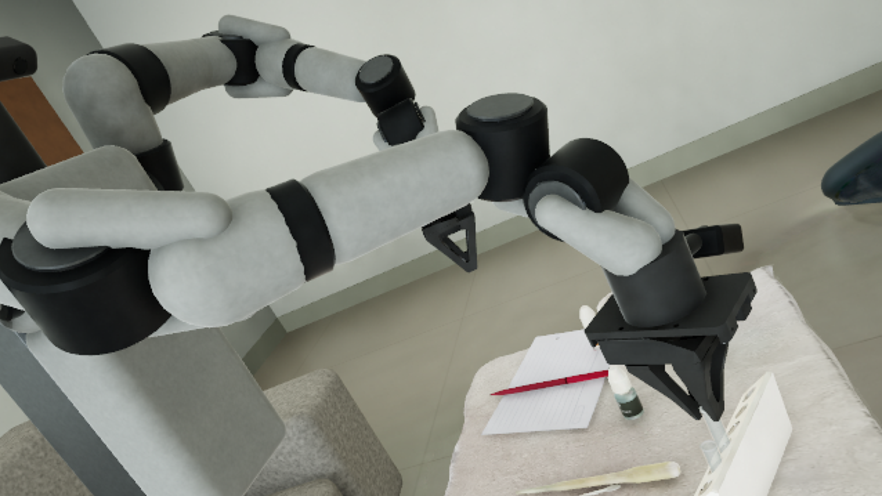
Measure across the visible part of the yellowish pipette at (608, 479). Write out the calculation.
Physical span: about 15.9 cm
Edge pixels: (515, 494), (679, 468)
Span in the image = sqrt((679 - 515)^2 + (494 - 468)^2) = 166 px
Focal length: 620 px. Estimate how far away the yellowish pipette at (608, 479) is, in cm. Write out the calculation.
Depth = focal length * physical span / span in the image = 620 * 15.9 / 166 = 59.4 cm
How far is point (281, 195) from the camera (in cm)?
37.3
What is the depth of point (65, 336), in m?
0.363
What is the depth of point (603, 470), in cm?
59.1
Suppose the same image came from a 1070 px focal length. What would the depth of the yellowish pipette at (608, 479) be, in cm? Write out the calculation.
Depth = focal length * physical span / span in the image = 1070 * 15.9 / 166 = 102.5 cm
